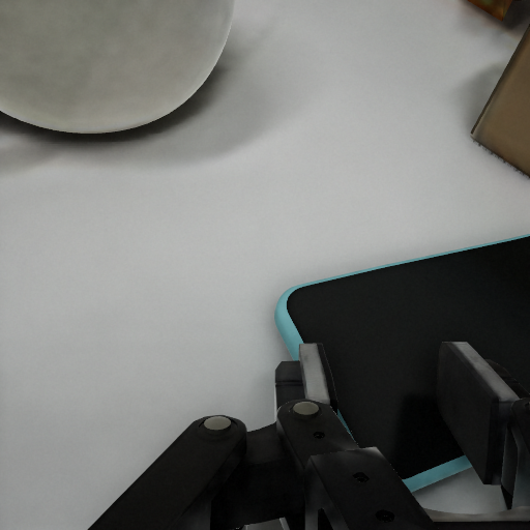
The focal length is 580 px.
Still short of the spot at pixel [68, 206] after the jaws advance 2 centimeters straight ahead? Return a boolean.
true

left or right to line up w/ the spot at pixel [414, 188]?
My answer: right.

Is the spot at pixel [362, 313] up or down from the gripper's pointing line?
It's up in the gripper's frame.

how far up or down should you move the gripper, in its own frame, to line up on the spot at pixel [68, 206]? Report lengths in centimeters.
Move the gripper 4.1 centimeters up.

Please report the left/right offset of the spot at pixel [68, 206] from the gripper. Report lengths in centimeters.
Something like 10.2 centimeters left.

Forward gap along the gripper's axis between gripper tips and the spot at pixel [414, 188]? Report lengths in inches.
Roughly 3.6 inches ahead of the tips.

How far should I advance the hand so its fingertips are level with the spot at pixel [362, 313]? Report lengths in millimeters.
Around 21 millimeters to go.

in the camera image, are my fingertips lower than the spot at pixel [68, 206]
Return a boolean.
True.

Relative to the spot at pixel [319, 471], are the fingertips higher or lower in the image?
In the image, the fingertips appear higher than the spot at pixel [319, 471].

